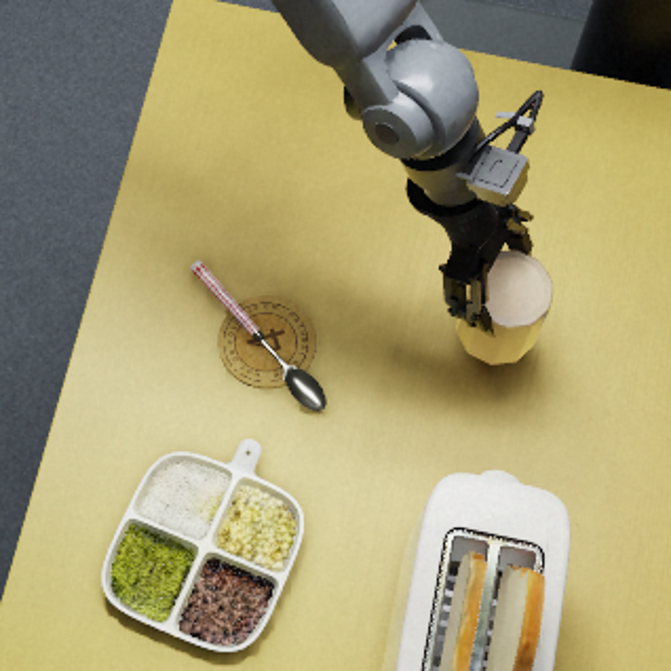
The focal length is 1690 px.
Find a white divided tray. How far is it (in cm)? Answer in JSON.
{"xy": [239, 471], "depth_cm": 163.5}
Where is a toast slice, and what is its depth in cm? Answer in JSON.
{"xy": [458, 655], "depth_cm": 140.6}
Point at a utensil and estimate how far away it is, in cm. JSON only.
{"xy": [302, 389], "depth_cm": 168.6}
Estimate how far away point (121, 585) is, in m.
1.594
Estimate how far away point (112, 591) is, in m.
1.598
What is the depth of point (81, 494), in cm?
164.1
